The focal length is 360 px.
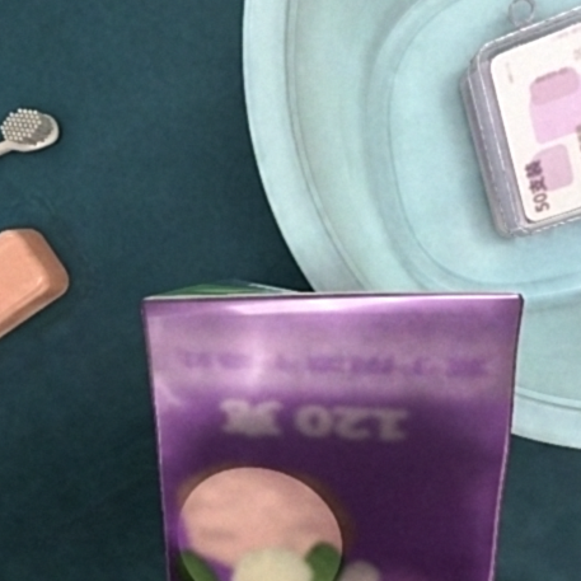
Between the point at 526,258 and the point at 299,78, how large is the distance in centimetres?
14.6

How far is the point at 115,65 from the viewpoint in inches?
8.68

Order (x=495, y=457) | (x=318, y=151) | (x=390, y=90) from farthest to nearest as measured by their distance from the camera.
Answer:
(x=390, y=90)
(x=318, y=151)
(x=495, y=457)

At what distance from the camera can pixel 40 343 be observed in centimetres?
24.3

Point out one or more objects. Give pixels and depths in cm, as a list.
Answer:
- purple toothpaste box (389,535): 5.2 cm
- clear floss pick box (568,103): 15.4 cm

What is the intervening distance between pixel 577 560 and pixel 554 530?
2.5cm

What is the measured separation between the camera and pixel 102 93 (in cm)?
22.3

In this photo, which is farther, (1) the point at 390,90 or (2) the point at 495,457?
(1) the point at 390,90

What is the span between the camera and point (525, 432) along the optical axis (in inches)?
4.49

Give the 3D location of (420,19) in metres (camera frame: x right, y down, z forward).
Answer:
(0.067, -0.133, 0.187)

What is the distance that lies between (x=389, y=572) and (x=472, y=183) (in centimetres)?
18.5

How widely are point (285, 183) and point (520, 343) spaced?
127mm

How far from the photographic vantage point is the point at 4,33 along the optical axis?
0.230 m

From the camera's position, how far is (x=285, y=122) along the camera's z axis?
0.121m

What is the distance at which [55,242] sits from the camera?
0.235m

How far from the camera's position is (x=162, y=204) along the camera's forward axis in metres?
0.222

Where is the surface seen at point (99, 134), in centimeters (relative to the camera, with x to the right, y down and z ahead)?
(-10.7, -8.7, 22.5)

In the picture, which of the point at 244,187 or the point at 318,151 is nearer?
the point at 318,151
